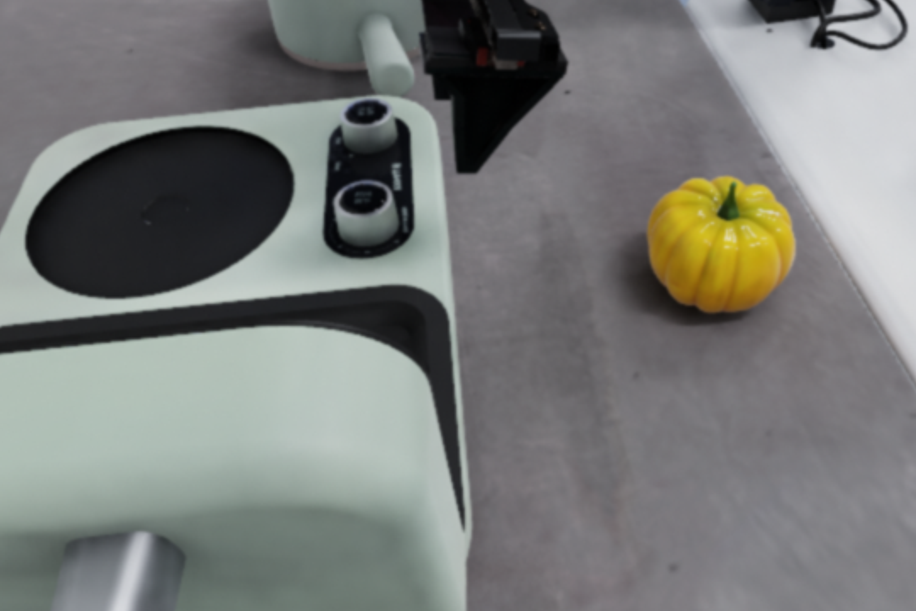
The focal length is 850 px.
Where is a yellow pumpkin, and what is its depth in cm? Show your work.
Location: (698, 228)
Edge pixels: (647, 244), (795, 244)
Apparent span = 795 - 647 = 148 px
True span ≈ 7.9 cm
Depth = focal length * true span / apparent span = 850 * 7.9 / 148 = 45.4 cm
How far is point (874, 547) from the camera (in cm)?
38.5
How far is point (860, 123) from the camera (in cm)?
60.5
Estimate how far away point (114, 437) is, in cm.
15.1
